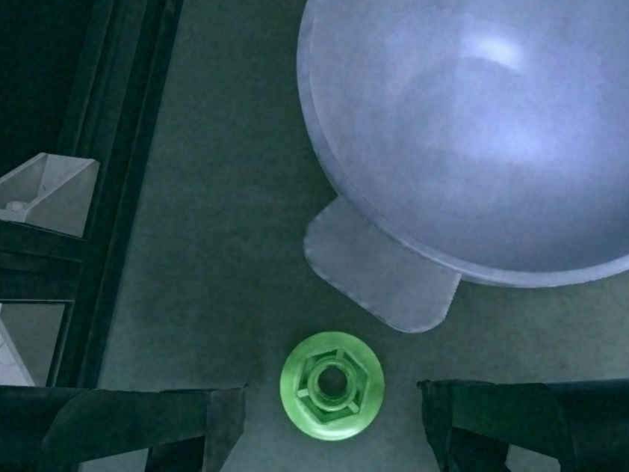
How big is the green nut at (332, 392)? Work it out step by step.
Real size ≈ 3.4 cm
Edges: (332, 331), (332, 440)
Apparent size = 440 - 331 = 109 px
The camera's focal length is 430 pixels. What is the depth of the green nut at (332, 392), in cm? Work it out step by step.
Depth = focal length * real size / apparent size = 430 * 3.4 / 109 = 13.4 cm
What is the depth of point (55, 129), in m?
0.157
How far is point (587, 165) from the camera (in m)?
0.154
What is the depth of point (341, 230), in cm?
10.8
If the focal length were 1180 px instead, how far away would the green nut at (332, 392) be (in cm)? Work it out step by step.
Depth = focal length * real size / apparent size = 1180 * 3.4 / 109 = 36.8 cm
